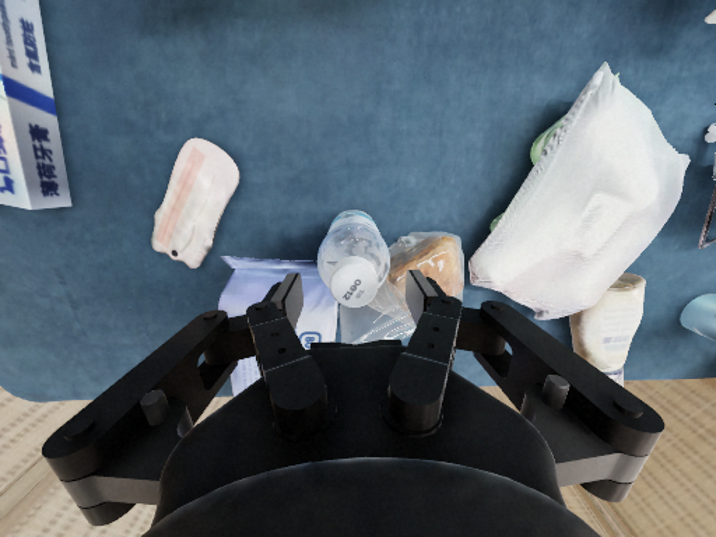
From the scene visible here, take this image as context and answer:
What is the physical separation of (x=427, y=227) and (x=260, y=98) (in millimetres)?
227

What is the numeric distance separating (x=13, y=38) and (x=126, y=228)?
0.574 ft

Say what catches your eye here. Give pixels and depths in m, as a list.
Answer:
- translucent plastic bag (616, 148): 0.234 m

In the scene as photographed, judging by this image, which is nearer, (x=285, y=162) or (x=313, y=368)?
(x=313, y=368)

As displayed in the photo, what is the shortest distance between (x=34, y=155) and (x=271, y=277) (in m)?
0.26

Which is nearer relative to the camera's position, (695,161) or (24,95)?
(24,95)

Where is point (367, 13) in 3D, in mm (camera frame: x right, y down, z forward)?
(9, -240, 243)

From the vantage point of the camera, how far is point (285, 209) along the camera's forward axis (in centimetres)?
30.4

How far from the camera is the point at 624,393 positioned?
2.52 inches

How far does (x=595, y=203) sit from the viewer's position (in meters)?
0.25

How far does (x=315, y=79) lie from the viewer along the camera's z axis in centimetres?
26.0

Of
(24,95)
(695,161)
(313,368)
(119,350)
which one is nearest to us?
(313,368)

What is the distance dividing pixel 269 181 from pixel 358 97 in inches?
5.13

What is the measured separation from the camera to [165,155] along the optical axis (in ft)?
0.93

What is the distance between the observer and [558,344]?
0.269 ft

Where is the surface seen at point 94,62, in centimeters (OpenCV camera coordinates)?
(-25.7, -20.1, 25.2)

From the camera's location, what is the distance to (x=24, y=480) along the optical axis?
48.9cm

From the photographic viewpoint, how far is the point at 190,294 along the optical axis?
0.34 metres
